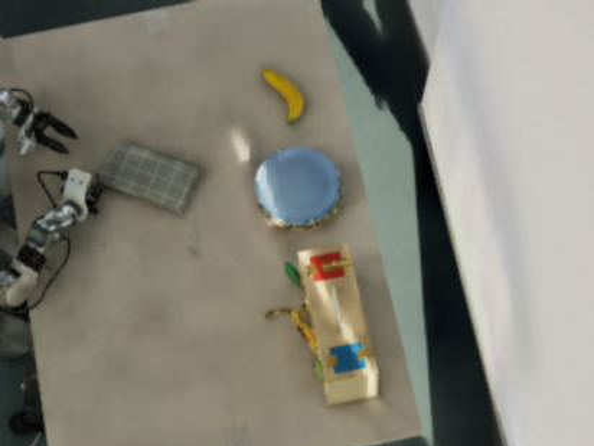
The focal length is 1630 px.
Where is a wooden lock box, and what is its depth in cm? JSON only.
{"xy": [322, 270], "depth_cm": 351.2}
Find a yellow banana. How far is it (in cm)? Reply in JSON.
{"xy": [296, 97], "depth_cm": 380.9}
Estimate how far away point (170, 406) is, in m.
3.527
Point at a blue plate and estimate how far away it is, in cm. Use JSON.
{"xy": [310, 173], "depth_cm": 371.3}
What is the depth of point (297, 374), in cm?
356.0
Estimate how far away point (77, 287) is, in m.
3.640
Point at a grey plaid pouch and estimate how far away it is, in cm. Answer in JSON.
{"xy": [170, 176], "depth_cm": 372.6}
